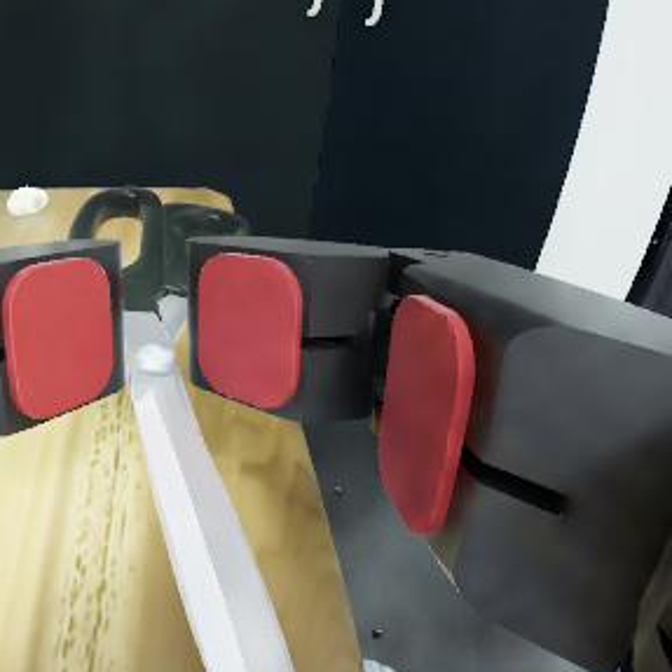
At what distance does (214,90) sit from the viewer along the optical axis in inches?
29.53

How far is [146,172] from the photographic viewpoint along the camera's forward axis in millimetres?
786

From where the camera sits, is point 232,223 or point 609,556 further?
point 232,223

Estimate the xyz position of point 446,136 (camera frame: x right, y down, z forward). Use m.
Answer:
(0.200, -0.336, 0.906)

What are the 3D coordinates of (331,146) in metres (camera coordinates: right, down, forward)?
(0.003, -0.301, 0.858)

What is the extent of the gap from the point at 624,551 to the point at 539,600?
0.014 m

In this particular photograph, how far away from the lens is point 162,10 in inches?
25.98

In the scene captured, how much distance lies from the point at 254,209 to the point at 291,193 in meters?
0.067

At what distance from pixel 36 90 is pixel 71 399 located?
746mm

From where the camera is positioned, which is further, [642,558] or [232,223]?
[232,223]

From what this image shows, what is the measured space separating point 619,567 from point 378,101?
87.6 cm

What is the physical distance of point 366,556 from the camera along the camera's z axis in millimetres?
574

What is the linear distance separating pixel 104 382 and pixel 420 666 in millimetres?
490

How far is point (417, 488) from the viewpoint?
0.265ft

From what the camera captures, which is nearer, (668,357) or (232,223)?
(668,357)

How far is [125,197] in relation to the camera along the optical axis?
229mm

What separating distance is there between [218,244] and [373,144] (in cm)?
80.9

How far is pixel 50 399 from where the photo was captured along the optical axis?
0.108 metres

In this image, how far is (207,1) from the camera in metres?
0.673

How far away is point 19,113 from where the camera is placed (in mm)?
666

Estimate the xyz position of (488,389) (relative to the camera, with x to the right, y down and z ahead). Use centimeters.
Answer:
(1.9, 0.6, 6.8)
